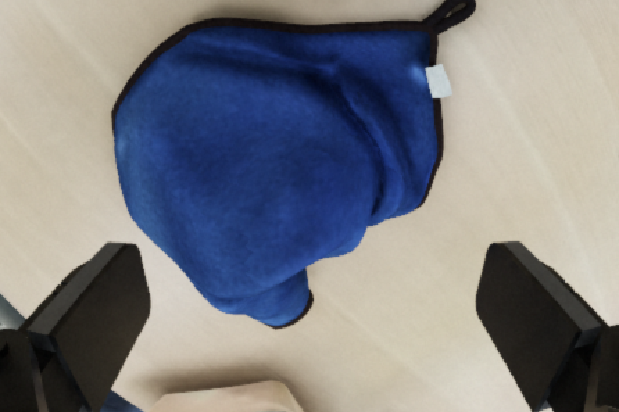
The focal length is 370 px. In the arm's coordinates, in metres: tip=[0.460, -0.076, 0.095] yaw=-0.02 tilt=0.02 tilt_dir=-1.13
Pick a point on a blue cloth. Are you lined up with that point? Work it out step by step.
Blue cloth: at (201, 175)
Where the gripper would land: (309, 168)
Offset right in the picture ≈ -0.052 m
Offset up in the picture ≈ -0.005 m
Picture right, in the arm's axes = (cos(yaw), sin(yaw)) = (cos(-0.02), sin(-0.02)) = (1.000, -0.020)
Picture up, in the arm's axes = (-sin(yaw), cos(yaw)) = (0.020, 1.000)
Move = offset right × picture right + offset up × picture up = -0.052 × (1.000, -0.020) + (-0.005) × (0.020, 1.000) = (-0.052, -0.004) m
Target = tip + move = (0.460, -0.076) + (-0.052, -0.004) = (0.408, -0.080) m
Length of the move = √((-0.052)² + (-0.004)²) = 0.052 m
Lined up (within 0.02 m)? 0.052 ≥ 0.02, so no
